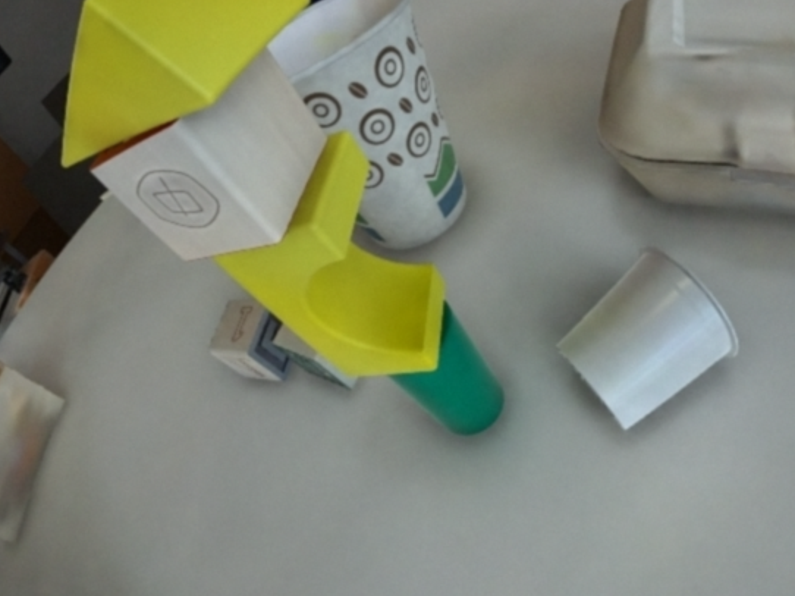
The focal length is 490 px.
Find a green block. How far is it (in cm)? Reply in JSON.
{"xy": [452, 394], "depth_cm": 15.1}
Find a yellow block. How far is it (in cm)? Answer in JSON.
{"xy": [187, 13], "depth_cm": 5.2}
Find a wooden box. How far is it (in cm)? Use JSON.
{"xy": [13, 416], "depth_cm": 25.3}
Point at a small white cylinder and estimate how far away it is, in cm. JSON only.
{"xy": [650, 360], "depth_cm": 13.5}
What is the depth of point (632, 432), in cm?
16.0
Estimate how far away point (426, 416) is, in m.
0.192
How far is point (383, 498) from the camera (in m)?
0.178
